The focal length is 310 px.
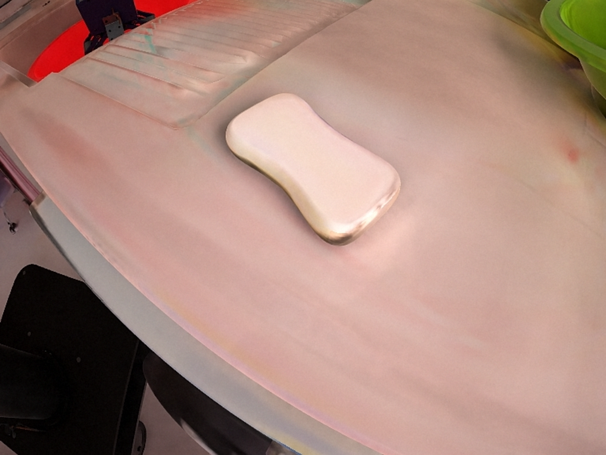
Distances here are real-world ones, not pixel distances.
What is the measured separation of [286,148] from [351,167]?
0.032 meters

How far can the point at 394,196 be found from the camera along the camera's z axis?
0.140m

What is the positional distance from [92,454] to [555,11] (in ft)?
3.573

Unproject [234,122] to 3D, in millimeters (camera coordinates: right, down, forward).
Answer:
(-35, -53, 152)

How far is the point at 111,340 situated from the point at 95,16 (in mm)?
640

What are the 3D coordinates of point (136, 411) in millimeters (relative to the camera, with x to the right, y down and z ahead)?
(-403, 445, 592)

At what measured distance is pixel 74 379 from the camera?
530 mm

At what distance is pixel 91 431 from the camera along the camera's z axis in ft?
1.564

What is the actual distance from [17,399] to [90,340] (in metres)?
0.239

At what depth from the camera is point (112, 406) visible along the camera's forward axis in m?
0.514

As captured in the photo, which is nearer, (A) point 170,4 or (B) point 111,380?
(A) point 170,4

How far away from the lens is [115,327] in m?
0.603

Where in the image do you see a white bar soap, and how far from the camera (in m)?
(343, 197), 0.134 m

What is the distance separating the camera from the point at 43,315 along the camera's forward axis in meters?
0.594

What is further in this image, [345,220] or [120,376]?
[120,376]

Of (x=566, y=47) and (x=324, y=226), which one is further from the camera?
(x=566, y=47)

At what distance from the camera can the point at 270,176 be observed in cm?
15.1

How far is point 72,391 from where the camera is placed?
51.5cm
